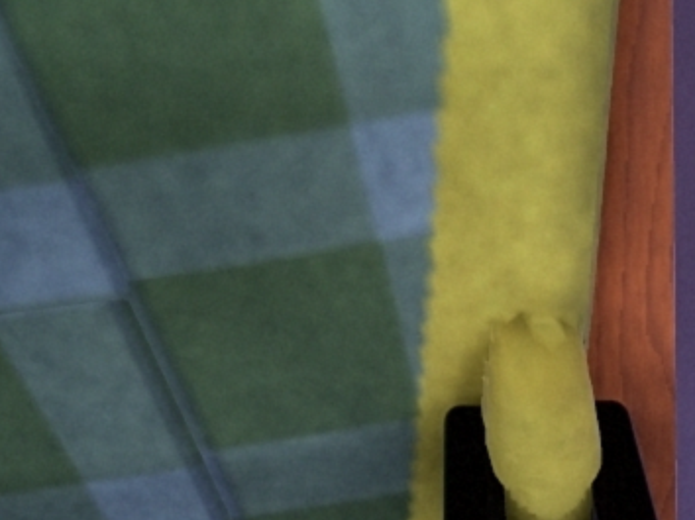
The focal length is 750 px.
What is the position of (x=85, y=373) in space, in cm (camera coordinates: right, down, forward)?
(-2.9, 1.3, 9.0)

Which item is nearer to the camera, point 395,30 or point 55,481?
point 395,30

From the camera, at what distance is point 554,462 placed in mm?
75

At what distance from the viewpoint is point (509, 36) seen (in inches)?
2.54

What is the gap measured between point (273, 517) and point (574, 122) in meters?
0.066

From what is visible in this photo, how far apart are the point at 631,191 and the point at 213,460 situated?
60 millimetres

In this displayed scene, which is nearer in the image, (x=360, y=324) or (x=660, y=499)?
(x=360, y=324)

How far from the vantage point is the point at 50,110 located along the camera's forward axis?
71 millimetres

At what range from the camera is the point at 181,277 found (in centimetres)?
8.1

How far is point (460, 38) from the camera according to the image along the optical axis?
65 mm

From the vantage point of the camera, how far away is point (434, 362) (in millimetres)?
87

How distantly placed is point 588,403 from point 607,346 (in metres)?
0.015

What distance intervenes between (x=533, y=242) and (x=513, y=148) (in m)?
0.011

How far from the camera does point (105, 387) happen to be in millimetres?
91

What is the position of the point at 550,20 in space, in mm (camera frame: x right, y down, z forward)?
(18, -21, 63)

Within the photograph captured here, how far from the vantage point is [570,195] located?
2.89 inches

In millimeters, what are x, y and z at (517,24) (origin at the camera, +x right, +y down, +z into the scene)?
(15, -21, 64)

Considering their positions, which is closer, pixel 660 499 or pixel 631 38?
pixel 631 38

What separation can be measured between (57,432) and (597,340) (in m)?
0.066

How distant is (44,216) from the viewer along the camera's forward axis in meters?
0.078
